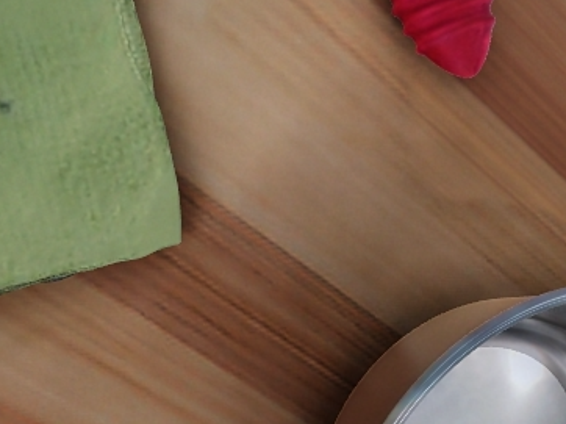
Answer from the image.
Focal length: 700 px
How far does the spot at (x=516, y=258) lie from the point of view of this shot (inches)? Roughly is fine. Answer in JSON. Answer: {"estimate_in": 7}
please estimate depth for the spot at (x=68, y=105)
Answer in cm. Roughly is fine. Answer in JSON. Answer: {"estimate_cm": 14}
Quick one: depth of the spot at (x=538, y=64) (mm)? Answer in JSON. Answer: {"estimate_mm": 179}
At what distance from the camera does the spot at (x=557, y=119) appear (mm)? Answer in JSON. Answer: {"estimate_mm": 183}
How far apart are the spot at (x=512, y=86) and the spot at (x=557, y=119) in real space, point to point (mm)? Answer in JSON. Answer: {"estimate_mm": 17}
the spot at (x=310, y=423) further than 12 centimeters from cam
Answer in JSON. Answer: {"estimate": true}
